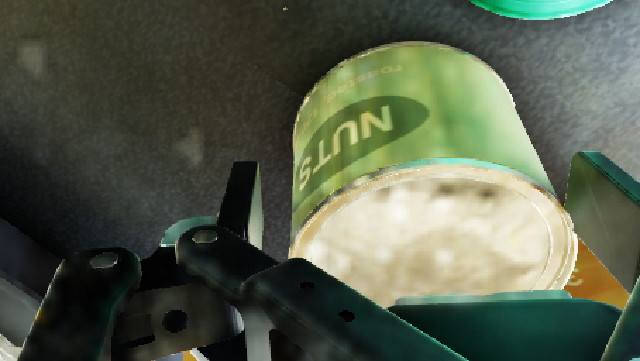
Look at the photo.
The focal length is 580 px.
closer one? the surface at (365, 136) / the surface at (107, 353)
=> The surface at (107, 353)
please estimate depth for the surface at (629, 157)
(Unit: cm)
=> 23 cm
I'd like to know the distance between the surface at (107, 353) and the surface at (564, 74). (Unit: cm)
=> 18 cm
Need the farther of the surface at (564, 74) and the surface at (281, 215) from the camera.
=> The surface at (281, 215)
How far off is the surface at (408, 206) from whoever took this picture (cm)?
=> 16 cm
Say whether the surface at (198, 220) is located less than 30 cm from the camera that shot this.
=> Yep
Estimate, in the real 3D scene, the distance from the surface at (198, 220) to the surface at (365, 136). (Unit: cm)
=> 6 cm
